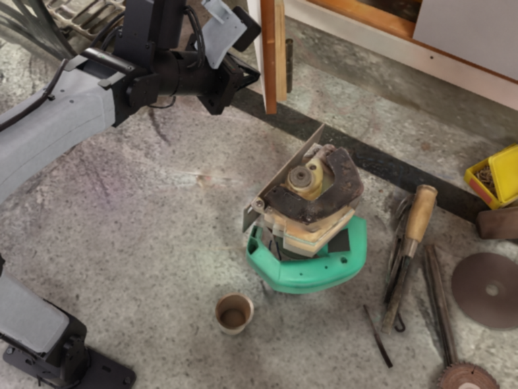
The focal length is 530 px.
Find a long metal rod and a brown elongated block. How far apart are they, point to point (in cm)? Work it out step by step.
Long metal rod: at (442, 319), depth ≈ 80.6 cm
Brown elongated block: at (484, 222), depth ≈ 85.9 cm
Offset in the image plane ≈ 16.6 cm
Depth offset = 85.9 - 80.6 = 5.3 cm
Distance = √(offset in the image plane² + depth offset²) = √(16.6² + 5.3²) = 17.4 cm
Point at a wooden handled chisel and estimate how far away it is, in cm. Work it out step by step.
Position in the image: (417, 221)
Opposite edges: (385, 333), (428, 185)
Span in the image = √((428 - 385)² + (333 - 185)²) = 154 px
Physical span ≈ 24.6 cm
Distance from the camera = focal length · physical span / span in the image = 530 · 24.6 / 154 = 84.7 cm
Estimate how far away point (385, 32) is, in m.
0.922
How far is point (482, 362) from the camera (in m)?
0.784
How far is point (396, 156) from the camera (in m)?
0.976
